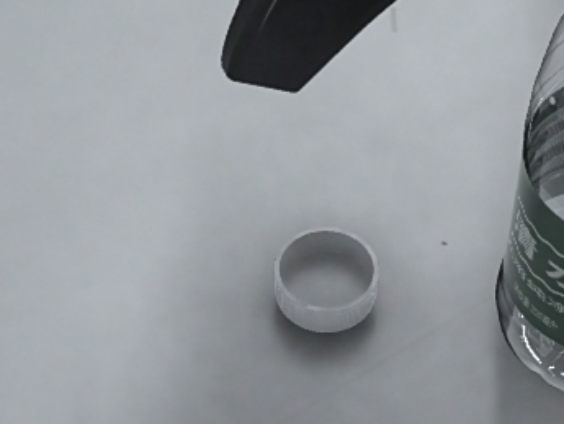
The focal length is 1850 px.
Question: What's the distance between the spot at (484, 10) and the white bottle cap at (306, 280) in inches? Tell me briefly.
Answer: Around 5.2 inches.

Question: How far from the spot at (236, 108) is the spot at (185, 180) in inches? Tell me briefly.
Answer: Straight line: 1.3 inches.

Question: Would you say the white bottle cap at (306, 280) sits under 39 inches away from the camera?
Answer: Yes.

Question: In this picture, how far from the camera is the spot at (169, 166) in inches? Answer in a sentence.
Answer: The spot at (169, 166) sits about 23.3 inches away.

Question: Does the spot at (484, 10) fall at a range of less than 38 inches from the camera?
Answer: Yes.

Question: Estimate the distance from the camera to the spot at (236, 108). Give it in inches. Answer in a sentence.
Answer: It's 23.9 inches away.

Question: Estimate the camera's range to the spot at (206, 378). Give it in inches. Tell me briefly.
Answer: Roughly 21.4 inches from the viewpoint.

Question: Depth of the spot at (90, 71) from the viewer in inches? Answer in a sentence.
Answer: It's 24.3 inches away.

